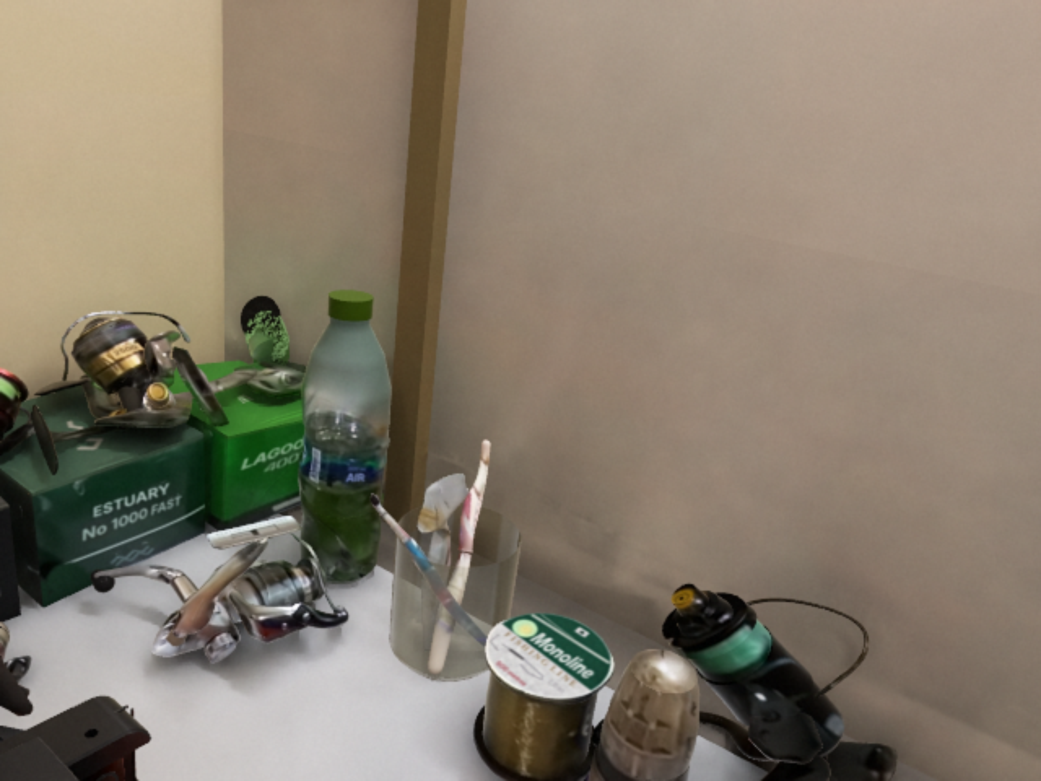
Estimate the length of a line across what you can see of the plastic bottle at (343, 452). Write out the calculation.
Actual span ≈ 20.0 cm
Edge pixels: (339, 584), (349, 320)
Span in pixels = √((349 − 339)² + (584 − 320)²) = 264 px
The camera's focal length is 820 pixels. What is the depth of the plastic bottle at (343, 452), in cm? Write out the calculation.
Distance = focal length × actual span ÷ span in pixels = 820 × 20.0 ÷ 264 = 62.1 cm
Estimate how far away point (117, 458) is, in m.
0.586
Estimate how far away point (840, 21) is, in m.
0.450
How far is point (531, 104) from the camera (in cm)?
56.9
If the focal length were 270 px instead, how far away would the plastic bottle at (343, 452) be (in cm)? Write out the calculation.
Distance = focal length × actual span ÷ span in pixels = 270 × 20.0 ÷ 264 = 20.5 cm
